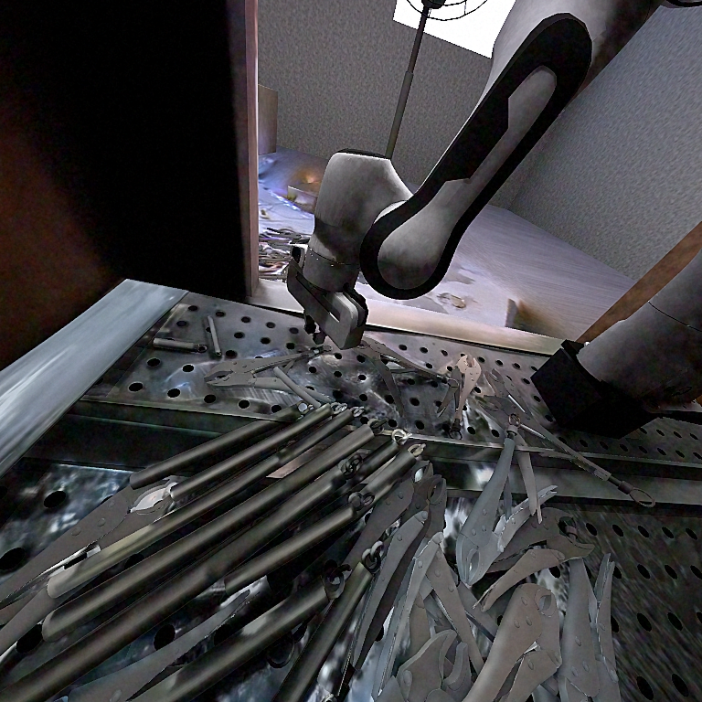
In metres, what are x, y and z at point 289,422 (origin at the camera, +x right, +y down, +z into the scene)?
(-0.082, 0.096, 0.346)

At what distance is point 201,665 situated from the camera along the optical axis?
0.681 feet

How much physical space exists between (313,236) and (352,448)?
0.961ft

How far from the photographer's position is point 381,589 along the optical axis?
25.7 cm

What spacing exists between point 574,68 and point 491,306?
1557 millimetres

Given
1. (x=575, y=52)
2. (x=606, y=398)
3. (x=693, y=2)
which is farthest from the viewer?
(x=606, y=398)

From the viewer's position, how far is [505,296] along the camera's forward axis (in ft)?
5.839

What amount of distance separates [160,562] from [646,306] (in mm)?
771

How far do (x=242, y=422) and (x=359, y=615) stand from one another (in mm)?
241

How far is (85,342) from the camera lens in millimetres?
368

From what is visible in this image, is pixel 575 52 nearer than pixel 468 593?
Yes

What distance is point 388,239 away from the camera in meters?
0.267

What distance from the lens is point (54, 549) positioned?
0.804 feet

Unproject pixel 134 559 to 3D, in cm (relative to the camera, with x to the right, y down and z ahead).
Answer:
(-26.2, 25.3, 31.4)

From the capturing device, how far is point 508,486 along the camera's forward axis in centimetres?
37.2

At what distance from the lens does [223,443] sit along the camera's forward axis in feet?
1.059

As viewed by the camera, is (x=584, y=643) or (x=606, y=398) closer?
(x=584, y=643)

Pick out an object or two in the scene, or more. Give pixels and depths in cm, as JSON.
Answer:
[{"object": "dark grey cylinder", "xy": [196, 583], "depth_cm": 22.3}, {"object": "heaped pliers", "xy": [394, 550], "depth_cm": 27.8}, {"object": "open grey pliers", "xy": [242, 369], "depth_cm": 44.7}]
